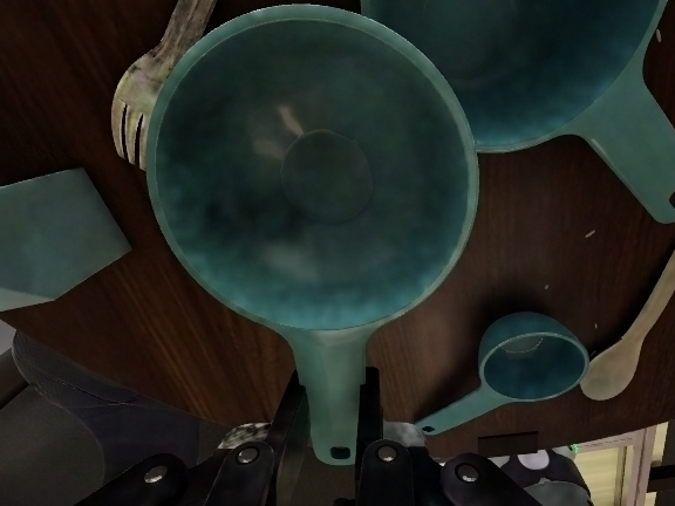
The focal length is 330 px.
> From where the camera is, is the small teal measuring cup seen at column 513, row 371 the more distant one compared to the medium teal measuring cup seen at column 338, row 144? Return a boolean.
true
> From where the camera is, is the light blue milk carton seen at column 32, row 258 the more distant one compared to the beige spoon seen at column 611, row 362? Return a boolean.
false
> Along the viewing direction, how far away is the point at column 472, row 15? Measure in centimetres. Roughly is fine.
14cm
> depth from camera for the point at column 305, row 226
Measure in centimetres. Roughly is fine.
12cm
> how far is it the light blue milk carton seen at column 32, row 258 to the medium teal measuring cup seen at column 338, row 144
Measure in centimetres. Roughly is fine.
15cm
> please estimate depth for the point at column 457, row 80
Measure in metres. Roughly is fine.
0.15m
